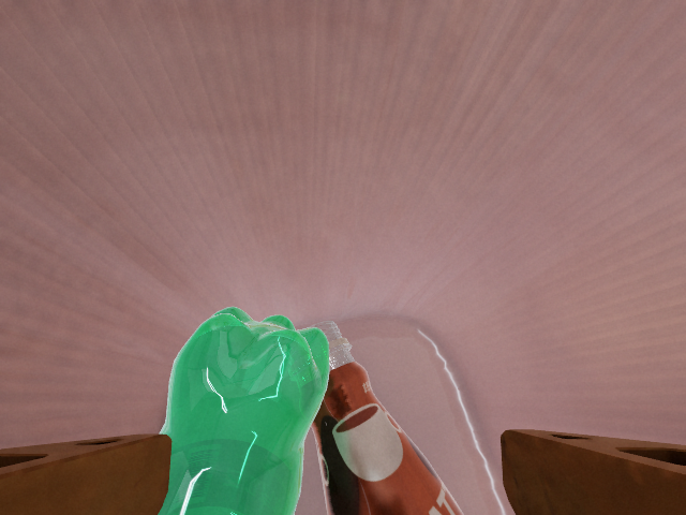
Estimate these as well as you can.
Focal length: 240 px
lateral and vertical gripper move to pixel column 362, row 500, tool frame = Right by 0.9 centimeters; down by 4.5 centimeters.
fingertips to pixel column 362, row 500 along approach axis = 4.6 centimeters.
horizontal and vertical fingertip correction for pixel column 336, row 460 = Left by 0.2 centimeters; down by 3.8 centimeters.
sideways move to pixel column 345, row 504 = Right by 0.2 centimeters.
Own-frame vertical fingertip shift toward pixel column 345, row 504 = Down.
